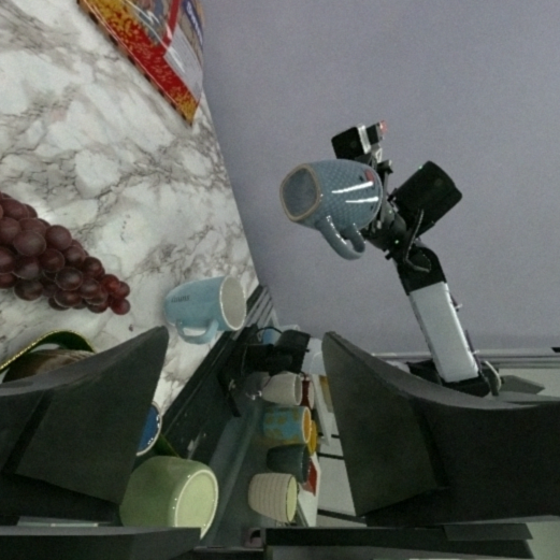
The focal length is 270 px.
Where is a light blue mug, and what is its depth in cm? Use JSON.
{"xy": [209, 296], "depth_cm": 37.3}
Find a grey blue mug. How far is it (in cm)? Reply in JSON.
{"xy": [341, 197], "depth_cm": 22.8}
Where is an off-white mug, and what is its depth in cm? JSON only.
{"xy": [288, 389], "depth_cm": 68.3}
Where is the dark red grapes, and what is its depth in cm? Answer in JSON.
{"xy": [0, 219], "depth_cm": 21.3}
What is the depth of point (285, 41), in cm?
56.1
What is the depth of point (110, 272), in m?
0.343
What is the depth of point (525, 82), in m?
0.498
